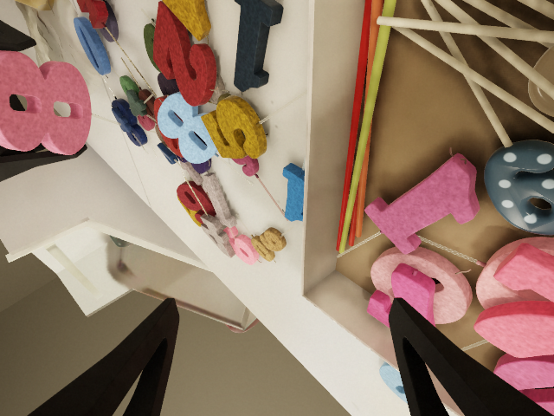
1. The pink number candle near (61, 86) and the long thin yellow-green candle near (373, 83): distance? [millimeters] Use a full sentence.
The pink number candle near (61, 86) and the long thin yellow-green candle near (373, 83) are 209 millimeters apart.
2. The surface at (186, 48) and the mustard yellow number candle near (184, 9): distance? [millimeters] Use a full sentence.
The surface at (186, 48) and the mustard yellow number candle near (184, 9) are 36 millimeters apart.
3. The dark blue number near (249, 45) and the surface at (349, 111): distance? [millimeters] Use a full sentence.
The dark blue number near (249, 45) and the surface at (349, 111) are 87 millimeters apart.
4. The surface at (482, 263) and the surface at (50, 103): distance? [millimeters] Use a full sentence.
The surface at (482, 263) and the surface at (50, 103) are 295 millimeters apart.
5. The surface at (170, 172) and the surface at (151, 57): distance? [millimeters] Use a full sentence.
The surface at (170, 172) and the surface at (151, 57) are 221 millimeters apart.
